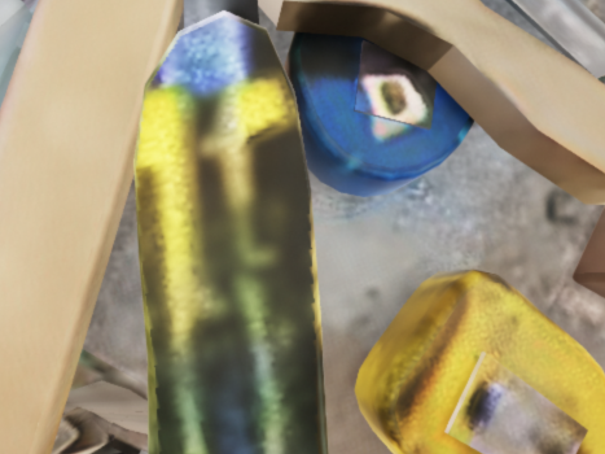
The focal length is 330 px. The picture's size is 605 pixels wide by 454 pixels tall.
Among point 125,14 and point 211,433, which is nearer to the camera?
point 211,433

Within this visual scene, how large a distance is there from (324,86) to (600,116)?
7.9 cm

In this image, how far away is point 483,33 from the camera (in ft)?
0.401

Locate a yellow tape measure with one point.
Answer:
(476, 404)

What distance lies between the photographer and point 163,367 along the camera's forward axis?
5.9 centimetres

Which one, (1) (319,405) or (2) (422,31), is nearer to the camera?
(1) (319,405)

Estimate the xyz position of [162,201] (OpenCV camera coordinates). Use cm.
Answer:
(-3.0, -0.5, 6.5)

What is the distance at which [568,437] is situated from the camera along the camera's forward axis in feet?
0.389

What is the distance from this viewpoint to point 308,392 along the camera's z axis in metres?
0.065

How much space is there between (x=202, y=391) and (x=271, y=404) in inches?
0.54

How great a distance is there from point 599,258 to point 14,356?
0.217 meters

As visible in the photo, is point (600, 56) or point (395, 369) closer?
point (395, 369)

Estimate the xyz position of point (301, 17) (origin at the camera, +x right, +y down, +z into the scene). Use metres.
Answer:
(-0.004, -0.070, 0.120)

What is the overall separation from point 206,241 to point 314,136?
0.237ft

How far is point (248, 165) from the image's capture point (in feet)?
0.231

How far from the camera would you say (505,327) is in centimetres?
12.6

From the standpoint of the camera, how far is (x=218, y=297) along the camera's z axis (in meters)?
0.064

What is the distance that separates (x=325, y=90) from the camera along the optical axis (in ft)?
0.412
